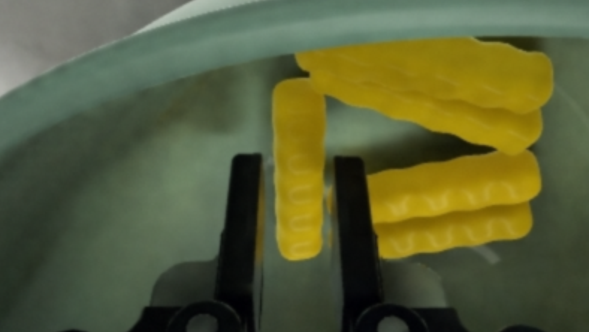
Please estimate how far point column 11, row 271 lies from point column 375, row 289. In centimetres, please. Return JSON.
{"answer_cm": 6.4}
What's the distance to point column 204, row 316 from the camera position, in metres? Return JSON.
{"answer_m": 0.096}
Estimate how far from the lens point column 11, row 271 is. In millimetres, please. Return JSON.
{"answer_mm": 108}
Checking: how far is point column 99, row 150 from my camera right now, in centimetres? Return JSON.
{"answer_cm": 11.5}
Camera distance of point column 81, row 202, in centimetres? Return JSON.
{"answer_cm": 12.0}
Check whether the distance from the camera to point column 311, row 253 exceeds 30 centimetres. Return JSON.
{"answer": false}
